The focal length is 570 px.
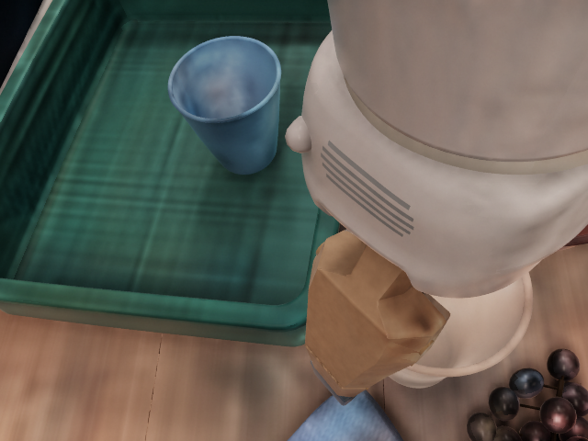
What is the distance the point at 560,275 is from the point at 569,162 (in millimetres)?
290

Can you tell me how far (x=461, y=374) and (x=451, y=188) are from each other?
0.493 ft

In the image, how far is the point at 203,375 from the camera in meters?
0.37

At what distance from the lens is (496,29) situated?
0.282 feet

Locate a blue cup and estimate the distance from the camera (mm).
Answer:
[241, 103], 447 mm

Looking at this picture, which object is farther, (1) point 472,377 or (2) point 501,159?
(1) point 472,377

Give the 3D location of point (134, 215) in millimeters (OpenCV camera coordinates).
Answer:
(-124, -4, 441)

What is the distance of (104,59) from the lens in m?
0.53

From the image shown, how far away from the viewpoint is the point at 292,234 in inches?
16.31

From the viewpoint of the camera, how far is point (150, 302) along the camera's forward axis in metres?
0.32

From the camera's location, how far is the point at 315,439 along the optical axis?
0.32 metres

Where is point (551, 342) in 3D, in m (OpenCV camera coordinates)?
(0.162, 0.076, 0.357)

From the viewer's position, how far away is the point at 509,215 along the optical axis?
0.392ft

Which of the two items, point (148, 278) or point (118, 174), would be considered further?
point (118, 174)

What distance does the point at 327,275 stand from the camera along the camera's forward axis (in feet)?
0.65

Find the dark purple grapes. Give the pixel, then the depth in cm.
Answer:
(554, 413), 30.7 cm

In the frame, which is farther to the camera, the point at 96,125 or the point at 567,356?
the point at 96,125

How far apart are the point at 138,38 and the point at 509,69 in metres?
0.51
